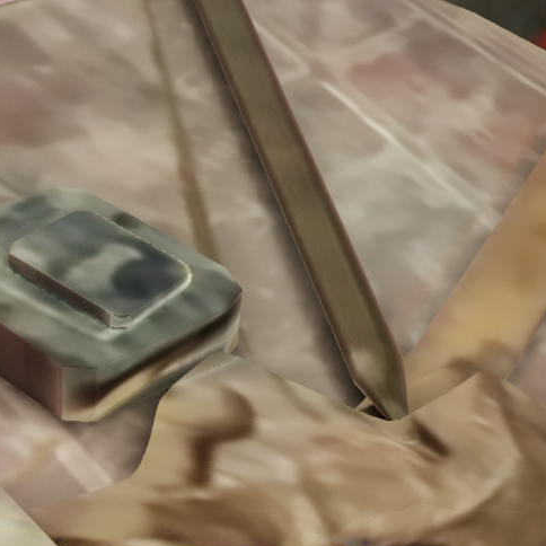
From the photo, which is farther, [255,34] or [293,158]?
[255,34]

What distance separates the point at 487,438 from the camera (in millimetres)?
454

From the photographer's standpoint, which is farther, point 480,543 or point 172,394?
point 172,394

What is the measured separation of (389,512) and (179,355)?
3.08 inches

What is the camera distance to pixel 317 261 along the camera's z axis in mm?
501

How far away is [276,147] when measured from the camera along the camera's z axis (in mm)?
531

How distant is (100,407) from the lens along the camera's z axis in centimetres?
47.0

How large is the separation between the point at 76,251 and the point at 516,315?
0.118 metres

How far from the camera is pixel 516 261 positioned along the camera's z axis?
52.2cm

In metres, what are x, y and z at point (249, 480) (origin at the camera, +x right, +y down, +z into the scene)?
(-0.005, 0.047, 0.432)

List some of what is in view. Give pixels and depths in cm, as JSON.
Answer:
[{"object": "grey rectangular block", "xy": [49, 296], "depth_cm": 47.5}, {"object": "long brown bar", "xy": [220, 1], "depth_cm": 57.8}]

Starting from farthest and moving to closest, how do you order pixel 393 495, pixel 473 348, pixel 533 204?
1. pixel 533 204
2. pixel 473 348
3. pixel 393 495

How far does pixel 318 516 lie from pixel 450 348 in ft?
0.293

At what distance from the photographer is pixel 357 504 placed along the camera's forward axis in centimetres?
42.5

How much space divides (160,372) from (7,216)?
5.9 centimetres

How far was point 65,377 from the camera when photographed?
461 millimetres

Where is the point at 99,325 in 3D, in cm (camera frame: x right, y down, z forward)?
(-4.2, 1.3, 46.9)

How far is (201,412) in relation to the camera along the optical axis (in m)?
0.462
